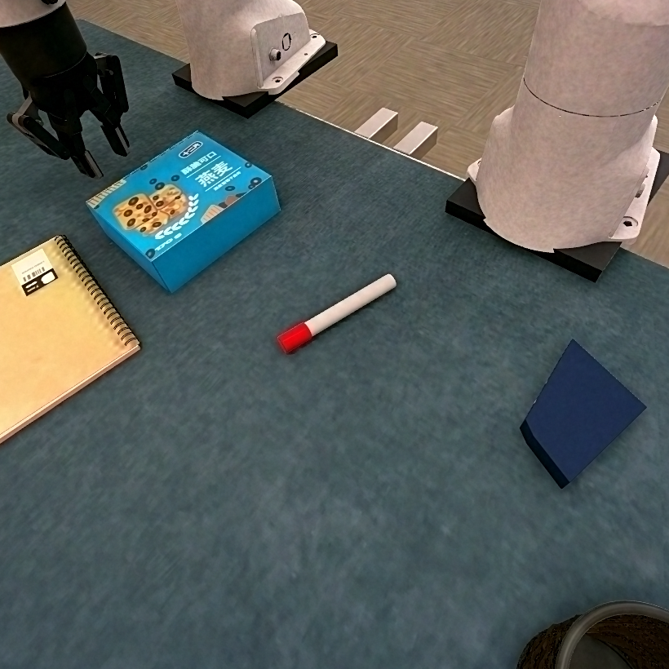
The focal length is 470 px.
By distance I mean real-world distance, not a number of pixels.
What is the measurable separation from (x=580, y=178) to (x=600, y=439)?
0.220m

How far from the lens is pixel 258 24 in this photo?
0.603m

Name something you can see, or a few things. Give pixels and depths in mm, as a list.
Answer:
- tan spiral notebook [72,334]: 469 mm
- cookie box [217,197]: 493 mm

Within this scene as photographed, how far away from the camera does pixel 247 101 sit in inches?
25.46

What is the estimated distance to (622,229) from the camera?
1.527ft

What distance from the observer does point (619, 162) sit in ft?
1.300

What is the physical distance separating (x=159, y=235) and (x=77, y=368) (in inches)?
5.99

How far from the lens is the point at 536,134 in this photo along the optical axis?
1.301 feet

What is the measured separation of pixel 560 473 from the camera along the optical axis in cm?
35.7

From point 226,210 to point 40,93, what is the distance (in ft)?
0.671

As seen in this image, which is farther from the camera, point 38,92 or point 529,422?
point 38,92

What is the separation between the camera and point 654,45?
31.2 cm

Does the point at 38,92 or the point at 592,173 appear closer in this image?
the point at 592,173

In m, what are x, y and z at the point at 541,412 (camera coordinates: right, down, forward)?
(0.163, 0.060, 0.379)

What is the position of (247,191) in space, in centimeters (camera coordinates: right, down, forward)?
(-9.4, -15.5, 49.4)

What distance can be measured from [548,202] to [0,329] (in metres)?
0.561

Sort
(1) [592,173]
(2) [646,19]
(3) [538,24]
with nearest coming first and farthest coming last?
(2) [646,19] → (3) [538,24] → (1) [592,173]

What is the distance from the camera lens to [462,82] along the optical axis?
1933mm
